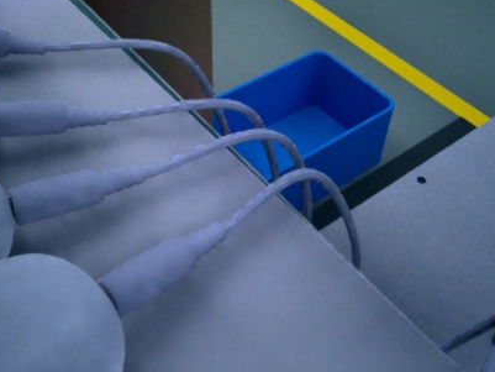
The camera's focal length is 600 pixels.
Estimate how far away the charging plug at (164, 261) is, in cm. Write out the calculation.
Real span ≈ 1.0 cm
Edge pixels: (155, 246), (177, 281)
Span in the image = √((177 - 155)² + (281 - 246)²) = 41 px
Depth = focal length · real span / span in the image = 600 · 1.0 / 41 = 14.6 cm
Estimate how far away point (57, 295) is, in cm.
12.3
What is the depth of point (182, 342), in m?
0.149
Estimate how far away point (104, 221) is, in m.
0.175
